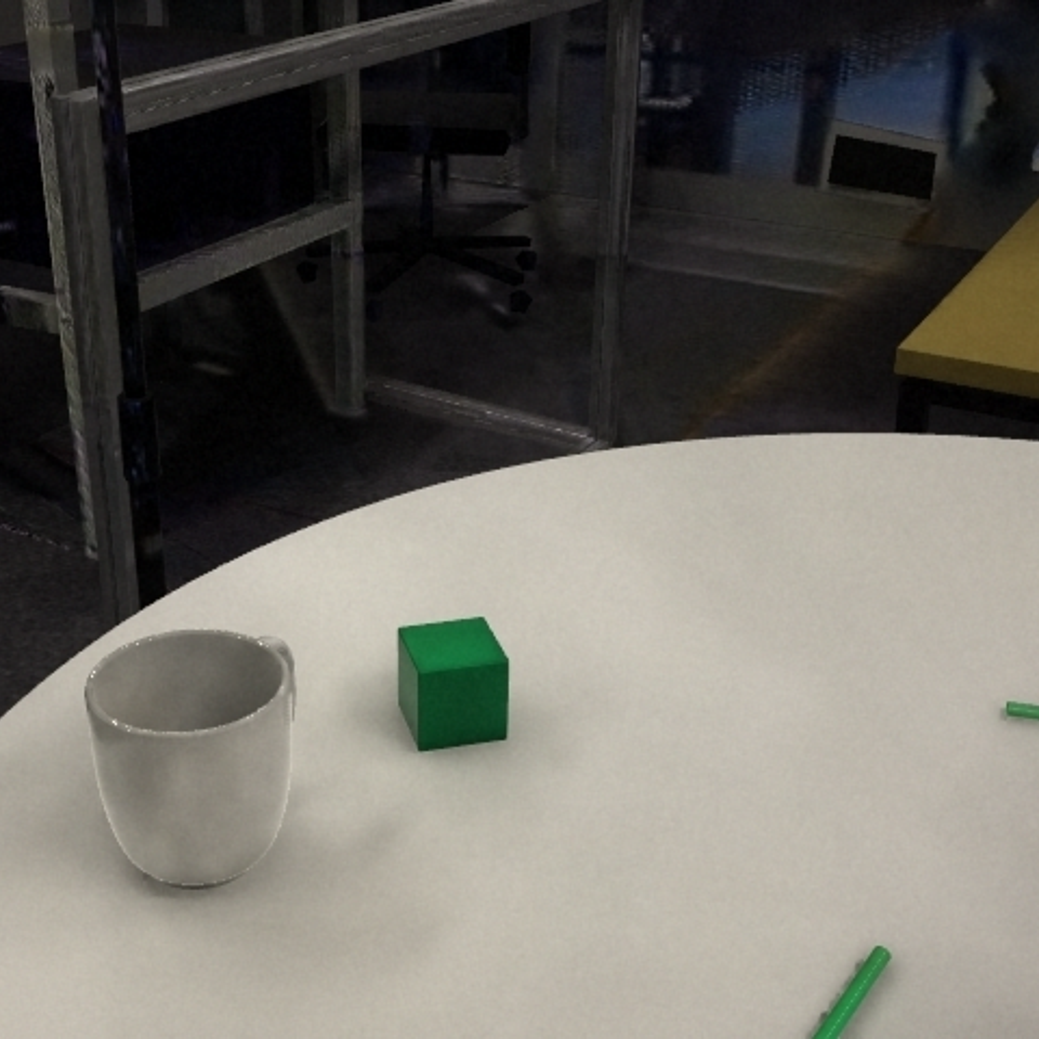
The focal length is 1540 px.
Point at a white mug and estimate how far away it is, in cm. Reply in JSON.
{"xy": [200, 767], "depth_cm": 66.4}
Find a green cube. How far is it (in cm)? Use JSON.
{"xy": [455, 708], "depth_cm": 80.7}
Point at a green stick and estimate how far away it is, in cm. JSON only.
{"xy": [873, 972], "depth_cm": 65.4}
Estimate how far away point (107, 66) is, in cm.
107.7
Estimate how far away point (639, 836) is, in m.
0.75
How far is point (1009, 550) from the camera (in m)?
1.02
